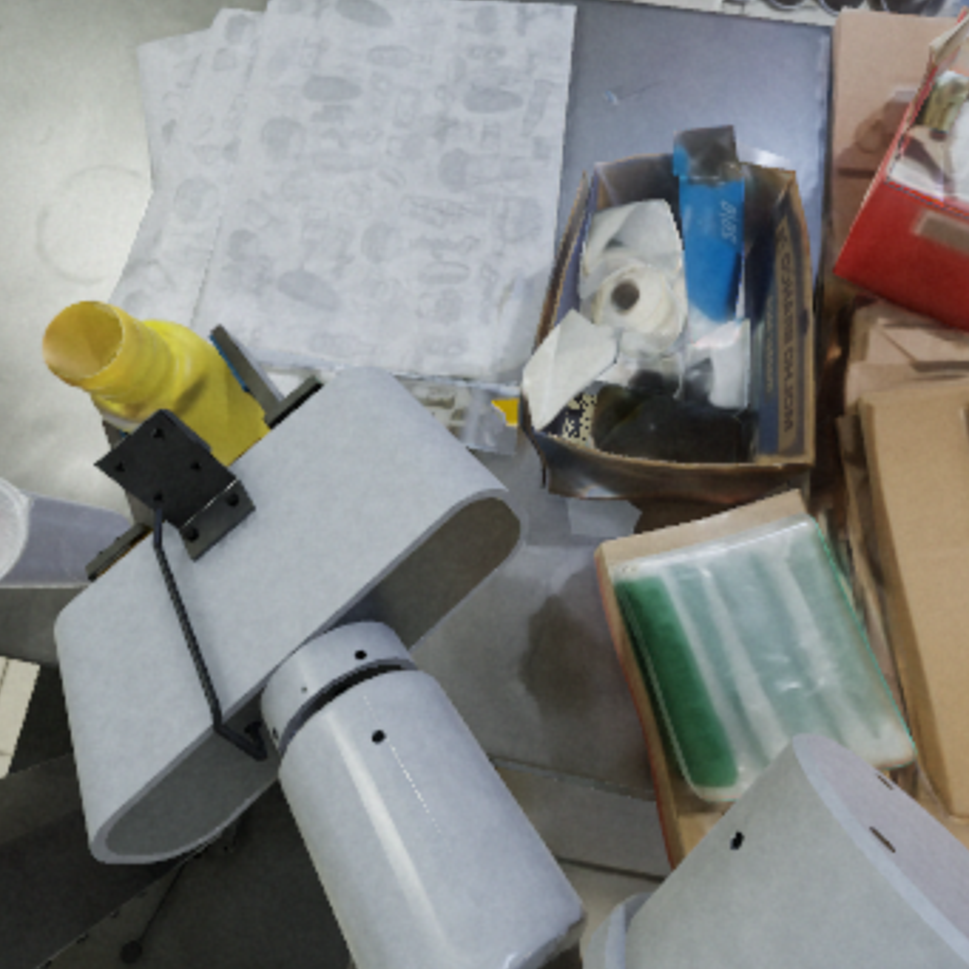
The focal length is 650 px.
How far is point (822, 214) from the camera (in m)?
0.550
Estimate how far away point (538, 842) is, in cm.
16.5
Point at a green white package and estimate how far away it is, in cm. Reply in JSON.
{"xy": [720, 669], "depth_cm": 34.2}
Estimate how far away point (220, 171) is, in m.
0.585
